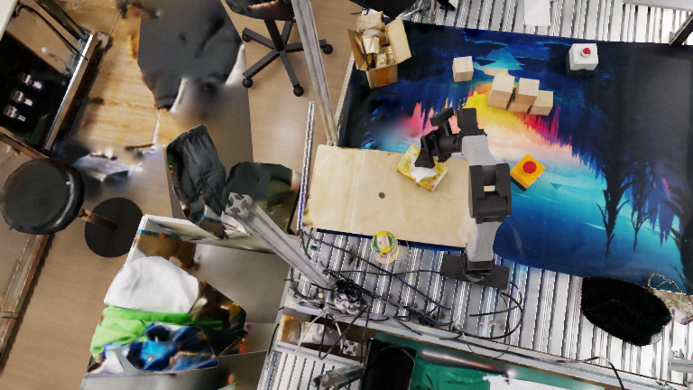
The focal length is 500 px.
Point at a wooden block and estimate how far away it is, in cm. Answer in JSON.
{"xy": [466, 70], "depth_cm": 166.3}
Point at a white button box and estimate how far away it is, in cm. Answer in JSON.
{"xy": [580, 54], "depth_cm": 161.3}
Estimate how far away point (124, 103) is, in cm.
271.8
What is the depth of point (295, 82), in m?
2.534
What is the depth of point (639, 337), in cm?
137.5
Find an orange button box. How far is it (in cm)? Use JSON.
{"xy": [525, 178], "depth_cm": 152.6}
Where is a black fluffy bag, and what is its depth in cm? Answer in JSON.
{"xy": [602, 303], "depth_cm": 140.3}
